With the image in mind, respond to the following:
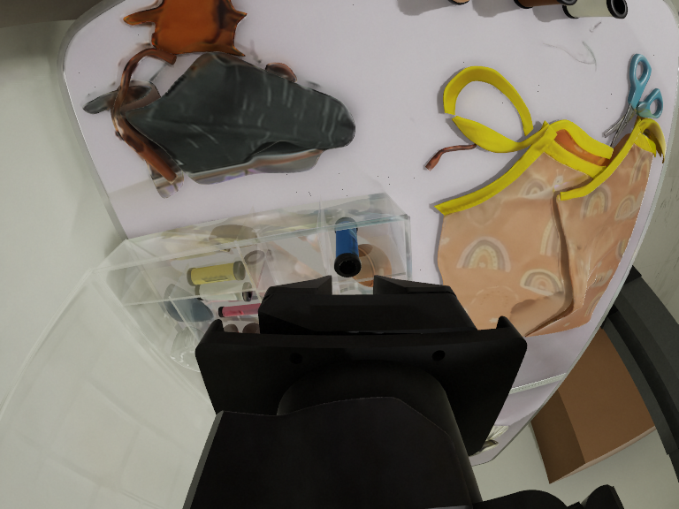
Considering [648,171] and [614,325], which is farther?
[614,325]

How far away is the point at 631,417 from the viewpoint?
0.946 metres

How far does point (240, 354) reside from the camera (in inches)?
3.18

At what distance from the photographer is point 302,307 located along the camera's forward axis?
0.329ft

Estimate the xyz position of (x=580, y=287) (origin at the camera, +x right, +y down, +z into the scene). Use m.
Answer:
(0.239, 0.033, 0.239)

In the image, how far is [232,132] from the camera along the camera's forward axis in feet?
0.597

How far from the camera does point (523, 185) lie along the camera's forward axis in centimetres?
21.9

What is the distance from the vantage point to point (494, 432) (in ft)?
1.807

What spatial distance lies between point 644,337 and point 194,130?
2.417ft

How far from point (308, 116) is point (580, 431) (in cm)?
177.6

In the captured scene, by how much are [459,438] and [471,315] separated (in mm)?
269

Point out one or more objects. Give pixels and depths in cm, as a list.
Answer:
- blue handled scissors (638, 87): 14.9 cm
- thin pink thread spool (243, 312): 29.2 cm
- dark grey fabric scrap (210, 98): 16.8 cm
- blue thread spool (344, 259): 20.2 cm
- peach printed cloth (545, 207): 22.8 cm
- orange-brown fabric scrap (190, 31): 14.8 cm

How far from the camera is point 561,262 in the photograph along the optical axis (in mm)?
243

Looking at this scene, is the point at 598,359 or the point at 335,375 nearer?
the point at 335,375

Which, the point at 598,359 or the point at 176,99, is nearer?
the point at 176,99

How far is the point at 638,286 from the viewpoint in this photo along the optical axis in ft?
1.362

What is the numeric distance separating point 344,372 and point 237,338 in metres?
0.031

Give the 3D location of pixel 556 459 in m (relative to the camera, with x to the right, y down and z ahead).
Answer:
(1.211, 1.147, 1.141)
